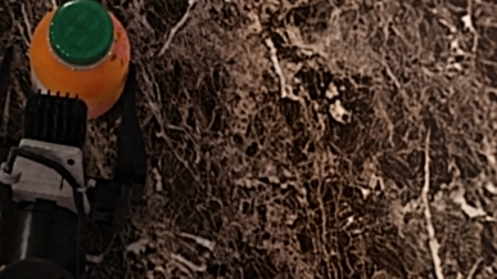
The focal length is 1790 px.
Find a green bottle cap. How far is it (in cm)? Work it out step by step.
Position in the image: (89, 22)
Opposite edges: (49, 32), (113, 32)
Size in pixels = 113 - 49 = 64 px
Actual size: about 4.0 cm
Distance from the camera = focal length * actual size / size in pixels = 1790 * 4.0 / 64 = 111.9 cm
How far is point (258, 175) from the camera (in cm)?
119.7
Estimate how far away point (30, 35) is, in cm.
121.5
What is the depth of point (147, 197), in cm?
119.1
